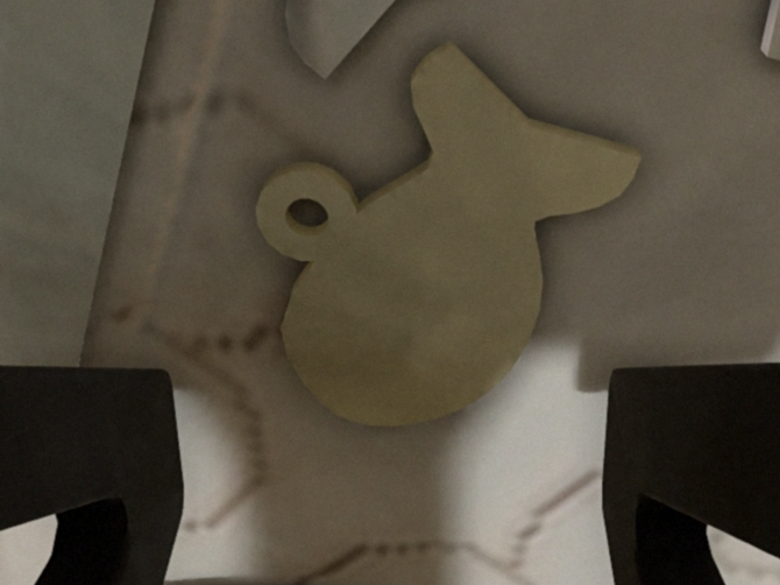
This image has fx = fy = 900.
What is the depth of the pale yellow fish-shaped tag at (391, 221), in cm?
8.6
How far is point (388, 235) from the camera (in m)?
0.084
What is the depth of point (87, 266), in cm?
8.7
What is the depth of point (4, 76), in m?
0.075
